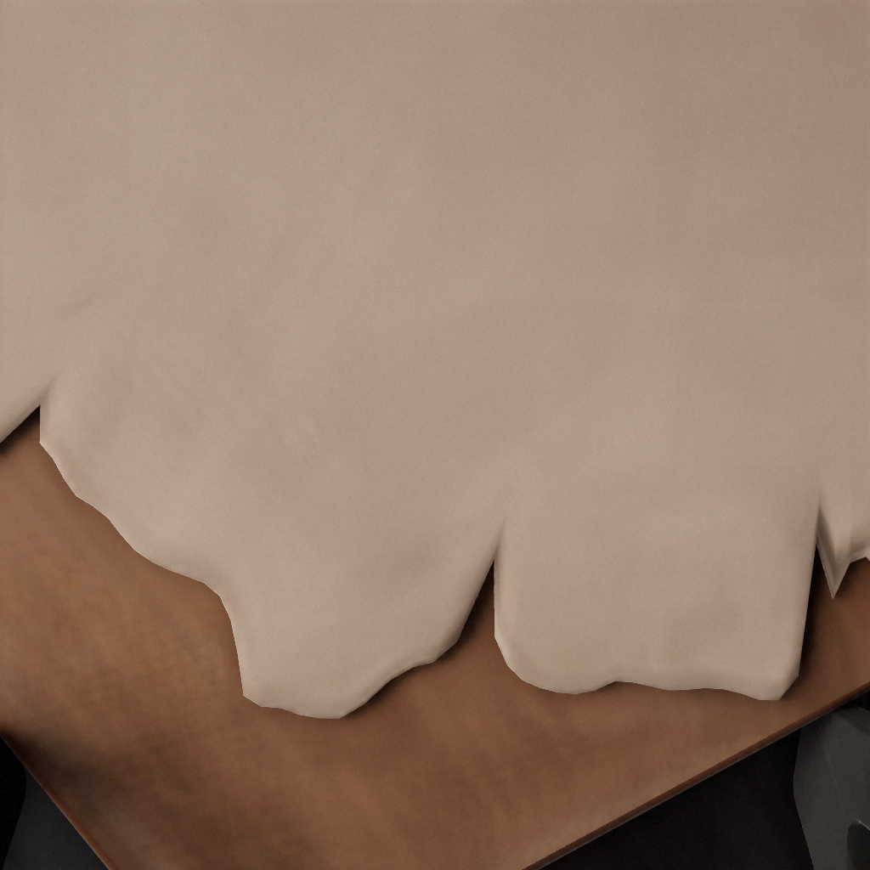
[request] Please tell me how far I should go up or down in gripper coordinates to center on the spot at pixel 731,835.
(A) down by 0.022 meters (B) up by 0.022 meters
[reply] A
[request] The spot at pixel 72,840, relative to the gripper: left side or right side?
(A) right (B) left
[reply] B
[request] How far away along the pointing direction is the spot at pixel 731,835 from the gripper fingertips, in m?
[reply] 0.009 meters
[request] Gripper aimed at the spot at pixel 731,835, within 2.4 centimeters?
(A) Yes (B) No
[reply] B
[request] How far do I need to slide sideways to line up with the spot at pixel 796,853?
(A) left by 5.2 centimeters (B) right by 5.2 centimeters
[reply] B
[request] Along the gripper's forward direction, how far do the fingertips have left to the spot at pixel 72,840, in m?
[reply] 0.007 meters
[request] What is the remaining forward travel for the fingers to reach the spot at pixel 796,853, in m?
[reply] 0.009 meters
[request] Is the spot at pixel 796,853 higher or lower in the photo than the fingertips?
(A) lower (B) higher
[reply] A
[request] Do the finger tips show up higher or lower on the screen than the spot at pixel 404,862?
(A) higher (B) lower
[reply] A
